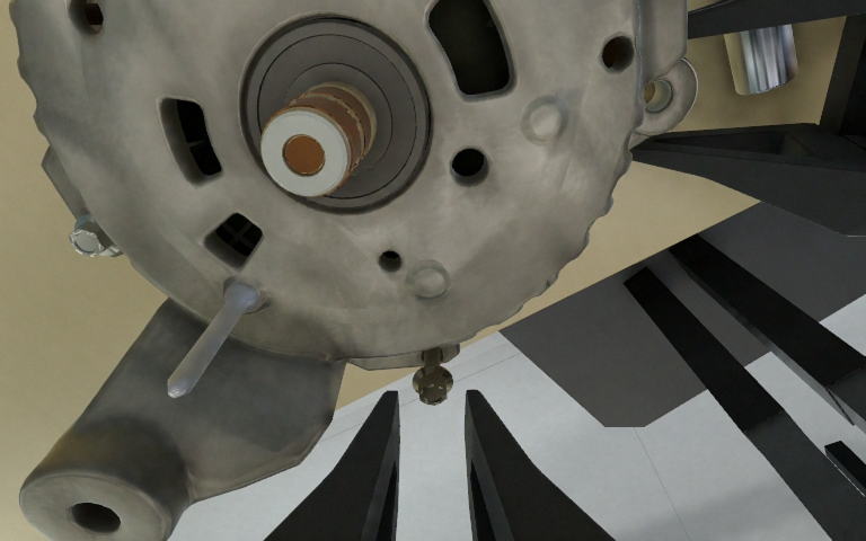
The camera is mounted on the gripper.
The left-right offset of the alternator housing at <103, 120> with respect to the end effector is 6 centimeters left.
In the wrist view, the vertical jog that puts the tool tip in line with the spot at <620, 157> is 6 centimeters up.
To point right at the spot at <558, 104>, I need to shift 2 centimeters right and 7 centimeters up.
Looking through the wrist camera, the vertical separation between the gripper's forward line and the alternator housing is 7 centimeters up.
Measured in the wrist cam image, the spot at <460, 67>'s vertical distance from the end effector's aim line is 7 centimeters up.
